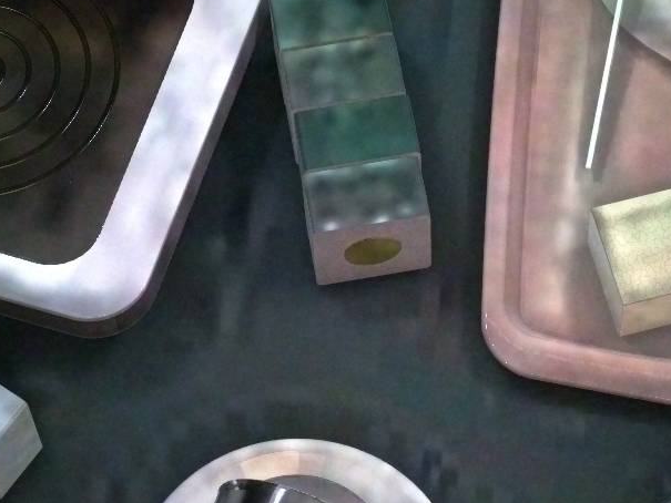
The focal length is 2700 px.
Is the gap between the camera and the dark green segmented block near (342, 75) smaller than 390 mm?

No.

How far is point (624, 16) from where the picture was taken, in mm?

888 mm.

How much distance lies between point (122, 150) and the dark green segmented block near (342, 75), point to point, in mm?

73 mm.

